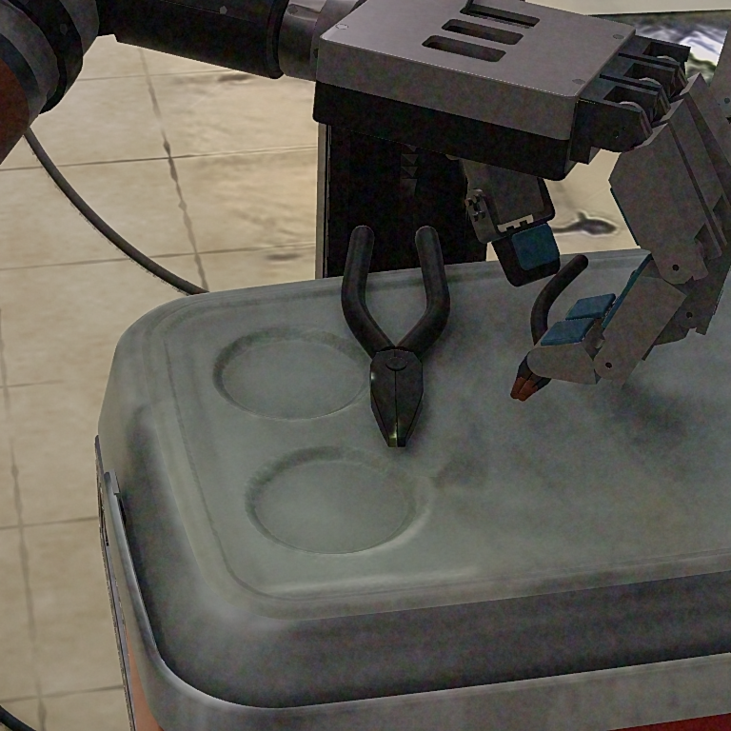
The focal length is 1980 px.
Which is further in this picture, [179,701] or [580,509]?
[580,509]

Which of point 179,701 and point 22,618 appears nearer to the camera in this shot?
point 179,701

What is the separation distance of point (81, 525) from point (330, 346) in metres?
1.497

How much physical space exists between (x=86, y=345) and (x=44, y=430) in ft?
0.664

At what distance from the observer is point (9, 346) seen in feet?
8.924

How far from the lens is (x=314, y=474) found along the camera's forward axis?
0.878m

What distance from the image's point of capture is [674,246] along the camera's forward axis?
813mm

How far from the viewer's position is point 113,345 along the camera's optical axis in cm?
273.2

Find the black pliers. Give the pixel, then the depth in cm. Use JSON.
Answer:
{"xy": [405, 374], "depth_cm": 91.8}

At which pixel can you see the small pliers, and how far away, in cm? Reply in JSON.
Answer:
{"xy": [541, 321], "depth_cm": 92.4}

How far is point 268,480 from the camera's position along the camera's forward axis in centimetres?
87.3

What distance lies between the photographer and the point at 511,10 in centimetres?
88.0

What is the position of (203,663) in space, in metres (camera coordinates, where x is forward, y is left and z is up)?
(0.800, 0.065, -0.120)

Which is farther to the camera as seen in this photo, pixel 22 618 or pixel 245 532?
pixel 22 618

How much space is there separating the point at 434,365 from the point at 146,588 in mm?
183

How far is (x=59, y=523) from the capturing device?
2.411 meters

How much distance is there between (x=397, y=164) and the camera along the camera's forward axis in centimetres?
166.4

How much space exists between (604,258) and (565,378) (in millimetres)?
181

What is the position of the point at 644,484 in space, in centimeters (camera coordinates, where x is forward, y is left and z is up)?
(87.3, -12.3, -5.3)
